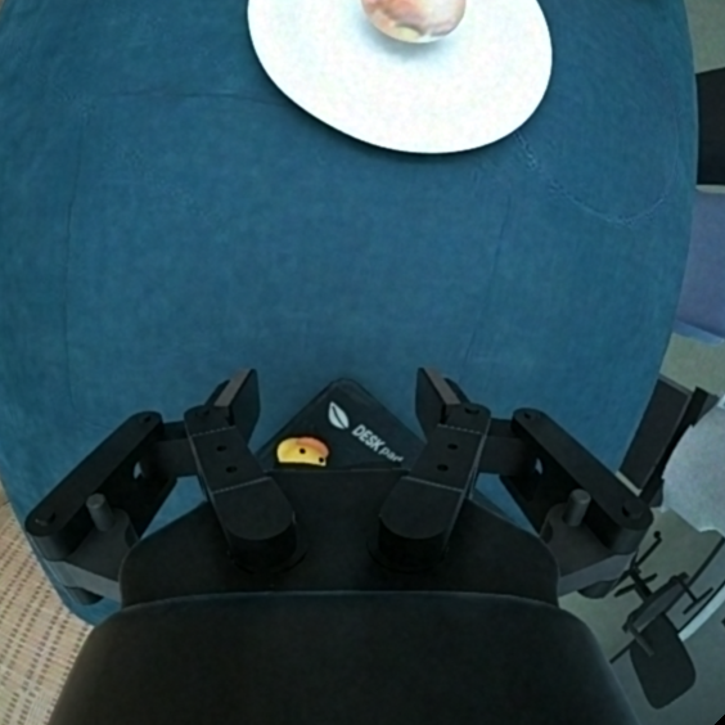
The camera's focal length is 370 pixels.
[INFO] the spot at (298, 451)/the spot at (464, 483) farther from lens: The spot at (298, 451).
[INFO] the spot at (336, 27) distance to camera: 16 centimetres.
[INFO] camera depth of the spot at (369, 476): 8 centimetres.
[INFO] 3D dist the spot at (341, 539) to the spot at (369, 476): 2 centimetres.
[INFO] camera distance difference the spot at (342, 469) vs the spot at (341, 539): 2 centimetres.
